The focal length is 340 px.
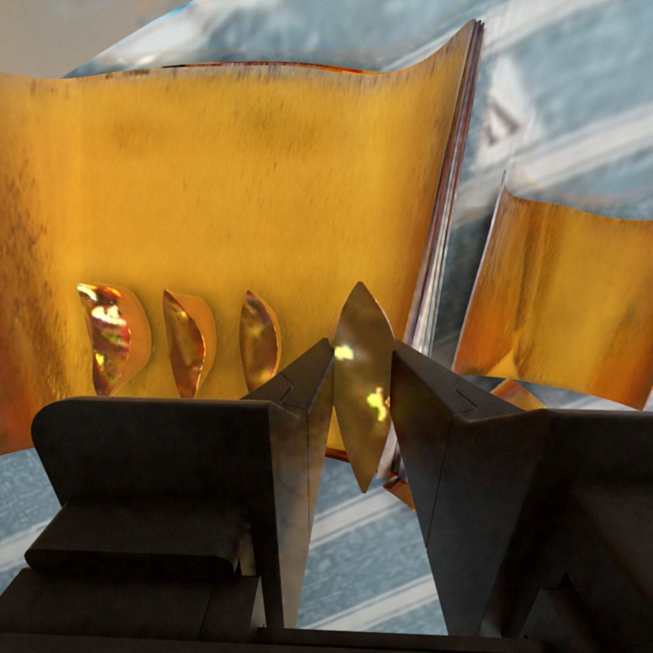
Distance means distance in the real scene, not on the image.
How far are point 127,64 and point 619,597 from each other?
0.903 ft

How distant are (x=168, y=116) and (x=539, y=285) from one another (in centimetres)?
23.5

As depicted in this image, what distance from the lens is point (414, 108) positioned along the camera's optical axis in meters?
0.17

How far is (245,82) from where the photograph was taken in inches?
7.32

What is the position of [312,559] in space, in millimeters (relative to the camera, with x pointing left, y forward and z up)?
(10, 237, -163)

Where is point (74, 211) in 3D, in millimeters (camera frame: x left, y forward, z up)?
(144, 195, 66)

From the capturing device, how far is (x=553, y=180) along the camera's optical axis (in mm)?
198

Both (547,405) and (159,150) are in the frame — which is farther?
(547,405)

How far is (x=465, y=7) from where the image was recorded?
7.29 inches

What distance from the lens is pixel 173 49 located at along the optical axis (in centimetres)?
19.0

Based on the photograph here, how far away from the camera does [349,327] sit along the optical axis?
9.3cm

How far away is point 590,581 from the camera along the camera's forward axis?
0.04 m

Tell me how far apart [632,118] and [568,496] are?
9.92 inches

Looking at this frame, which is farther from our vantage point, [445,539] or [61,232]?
[61,232]

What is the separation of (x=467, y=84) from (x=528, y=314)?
0.13 m

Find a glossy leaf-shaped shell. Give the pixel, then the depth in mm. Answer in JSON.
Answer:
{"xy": [354, 367], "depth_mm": 98}

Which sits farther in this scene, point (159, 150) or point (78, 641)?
point (159, 150)

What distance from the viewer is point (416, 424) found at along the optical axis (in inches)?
3.12
